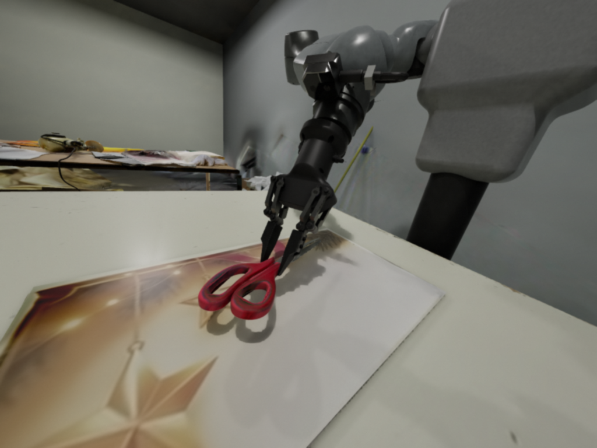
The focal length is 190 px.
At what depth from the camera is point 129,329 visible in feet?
0.63

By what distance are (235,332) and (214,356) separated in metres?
0.03

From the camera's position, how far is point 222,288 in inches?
10.22

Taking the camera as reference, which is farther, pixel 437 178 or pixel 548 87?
pixel 437 178

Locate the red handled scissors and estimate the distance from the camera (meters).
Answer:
(254, 276), 0.215 meters

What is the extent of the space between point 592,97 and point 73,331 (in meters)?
0.86

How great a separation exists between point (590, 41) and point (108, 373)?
745 millimetres

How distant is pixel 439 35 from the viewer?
450mm

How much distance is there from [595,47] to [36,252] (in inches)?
35.67

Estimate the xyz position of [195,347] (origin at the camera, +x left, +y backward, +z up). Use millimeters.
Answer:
(99, -183, -118)

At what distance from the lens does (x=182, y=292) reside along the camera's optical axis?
0.24 meters

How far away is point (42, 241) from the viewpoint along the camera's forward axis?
1.024 feet

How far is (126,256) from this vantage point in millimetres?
304

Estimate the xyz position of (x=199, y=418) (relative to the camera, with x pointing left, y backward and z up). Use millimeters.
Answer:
(71, -138, -140)

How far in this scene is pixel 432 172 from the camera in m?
0.53

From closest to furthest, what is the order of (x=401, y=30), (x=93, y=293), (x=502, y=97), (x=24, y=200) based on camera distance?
1. (x=93, y=293)
2. (x=502, y=97)
3. (x=24, y=200)
4. (x=401, y=30)

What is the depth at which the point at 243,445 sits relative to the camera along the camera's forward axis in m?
0.13

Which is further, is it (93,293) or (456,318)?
(456,318)
